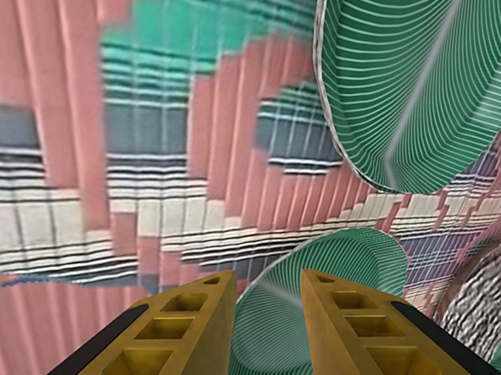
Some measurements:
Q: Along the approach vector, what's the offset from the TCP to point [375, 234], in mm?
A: 169 mm
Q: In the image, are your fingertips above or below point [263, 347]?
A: above
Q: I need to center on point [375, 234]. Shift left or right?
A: right
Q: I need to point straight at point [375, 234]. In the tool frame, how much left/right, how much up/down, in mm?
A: right: 144 mm and down: 89 mm
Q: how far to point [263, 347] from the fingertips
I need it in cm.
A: 29.2 cm
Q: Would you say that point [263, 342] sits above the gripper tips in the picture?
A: no
